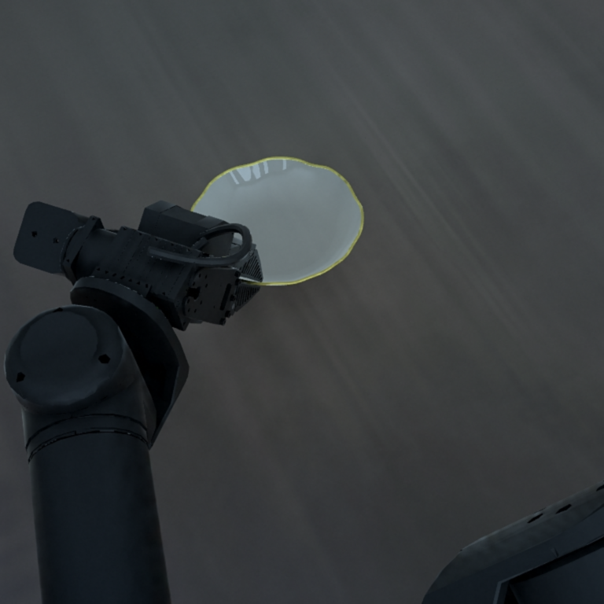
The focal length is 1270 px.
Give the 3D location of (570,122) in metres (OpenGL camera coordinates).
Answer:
(0.268, 0.179, -1.266)

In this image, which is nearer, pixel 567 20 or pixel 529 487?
pixel 529 487

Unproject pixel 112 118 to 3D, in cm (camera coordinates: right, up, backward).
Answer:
(-19.5, 18.8, -130.0)

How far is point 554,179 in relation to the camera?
122.0cm

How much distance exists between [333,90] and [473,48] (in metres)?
0.16

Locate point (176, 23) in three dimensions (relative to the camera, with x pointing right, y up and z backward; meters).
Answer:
(-0.137, 0.304, -1.385)

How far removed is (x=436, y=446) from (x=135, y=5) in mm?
646

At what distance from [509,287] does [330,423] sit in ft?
0.70

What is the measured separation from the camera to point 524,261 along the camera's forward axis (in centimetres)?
116.1

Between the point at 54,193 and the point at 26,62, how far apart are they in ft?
0.65

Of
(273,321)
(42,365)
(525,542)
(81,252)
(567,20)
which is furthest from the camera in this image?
(567,20)

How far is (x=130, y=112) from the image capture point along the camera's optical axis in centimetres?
130.4

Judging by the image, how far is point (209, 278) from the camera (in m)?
0.86

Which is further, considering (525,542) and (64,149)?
(64,149)

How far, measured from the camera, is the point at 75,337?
77.7 cm

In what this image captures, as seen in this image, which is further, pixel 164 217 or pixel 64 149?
pixel 64 149

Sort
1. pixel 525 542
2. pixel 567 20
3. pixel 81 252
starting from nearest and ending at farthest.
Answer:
pixel 525 542 < pixel 81 252 < pixel 567 20

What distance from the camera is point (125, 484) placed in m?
0.75

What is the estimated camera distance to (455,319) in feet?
3.69

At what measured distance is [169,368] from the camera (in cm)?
87.1

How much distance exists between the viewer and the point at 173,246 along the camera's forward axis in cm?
84.1

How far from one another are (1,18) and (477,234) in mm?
598

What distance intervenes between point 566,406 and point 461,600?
23.81 inches
